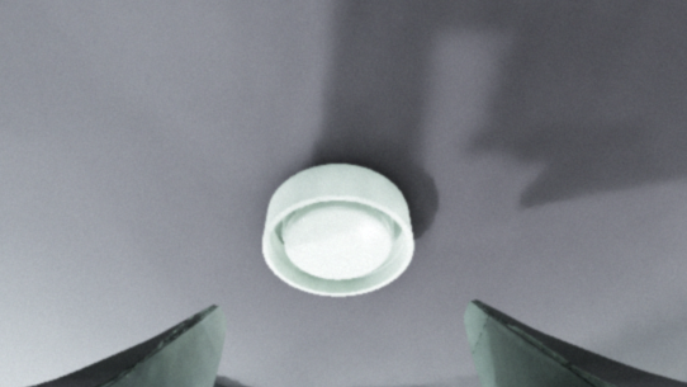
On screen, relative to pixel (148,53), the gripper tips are lower.
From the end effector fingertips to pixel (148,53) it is 4 inches.
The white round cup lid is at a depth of 6 inches.
